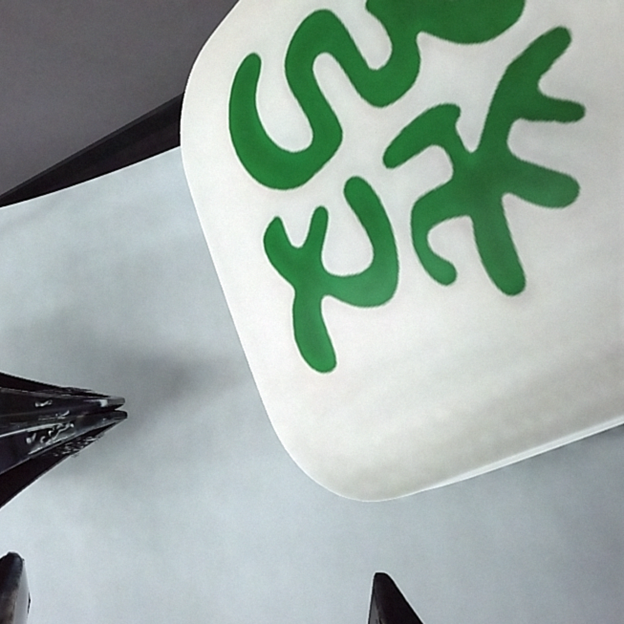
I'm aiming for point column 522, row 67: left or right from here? Right.
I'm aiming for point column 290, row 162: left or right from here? Right.
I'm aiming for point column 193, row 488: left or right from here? Left.
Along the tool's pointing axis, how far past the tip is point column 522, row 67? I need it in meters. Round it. Approximately 0.02m.
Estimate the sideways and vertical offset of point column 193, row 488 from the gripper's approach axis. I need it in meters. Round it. Left 0.02m, down 0.08m.
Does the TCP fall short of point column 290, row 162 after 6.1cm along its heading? Nope.
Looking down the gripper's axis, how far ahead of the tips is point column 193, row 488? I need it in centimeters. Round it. Approximately 12cm.
